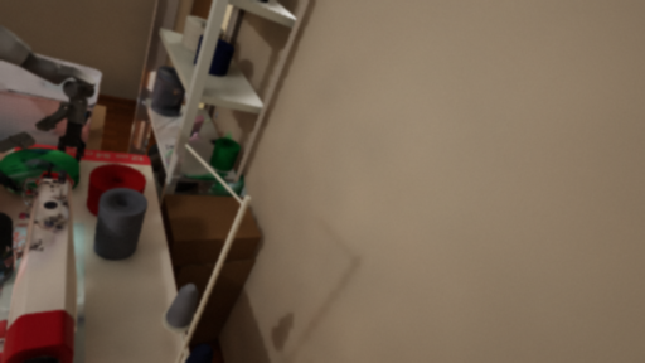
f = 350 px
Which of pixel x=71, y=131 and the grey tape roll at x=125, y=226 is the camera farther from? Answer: Pixel x=71, y=131 is farther.
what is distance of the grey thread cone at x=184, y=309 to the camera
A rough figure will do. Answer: About 0.85 meters.
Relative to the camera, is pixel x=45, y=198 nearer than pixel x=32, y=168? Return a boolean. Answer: true
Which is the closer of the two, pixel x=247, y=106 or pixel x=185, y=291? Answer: Pixel x=185, y=291 is nearer.
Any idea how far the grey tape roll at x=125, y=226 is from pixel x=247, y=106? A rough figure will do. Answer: It's about 0.68 meters.
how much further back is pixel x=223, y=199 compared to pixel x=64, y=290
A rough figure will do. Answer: About 0.82 meters further away.
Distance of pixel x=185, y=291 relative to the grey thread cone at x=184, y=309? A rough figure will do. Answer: Roughly 0.05 meters.
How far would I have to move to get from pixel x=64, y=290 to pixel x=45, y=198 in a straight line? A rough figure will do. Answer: 0.30 meters
